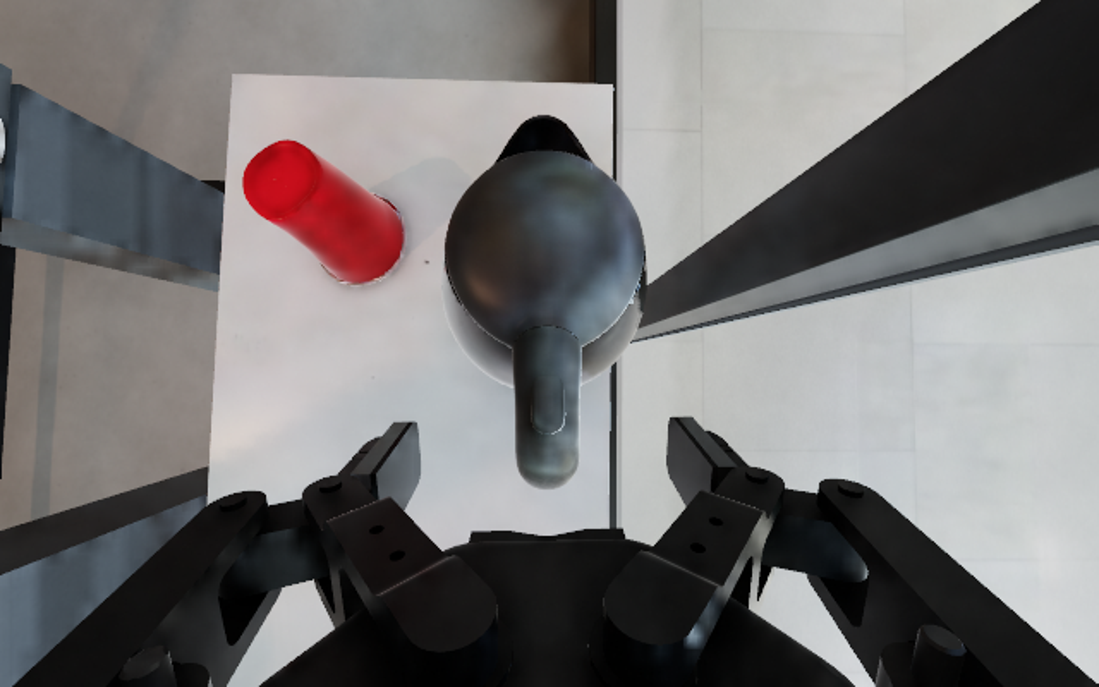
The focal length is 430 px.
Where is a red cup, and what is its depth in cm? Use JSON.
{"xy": [342, 217], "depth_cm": 35.1}
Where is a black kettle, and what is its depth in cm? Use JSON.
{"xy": [560, 263], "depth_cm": 22.4}
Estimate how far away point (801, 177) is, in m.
0.22
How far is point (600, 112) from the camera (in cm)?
45.3
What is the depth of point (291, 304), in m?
0.44
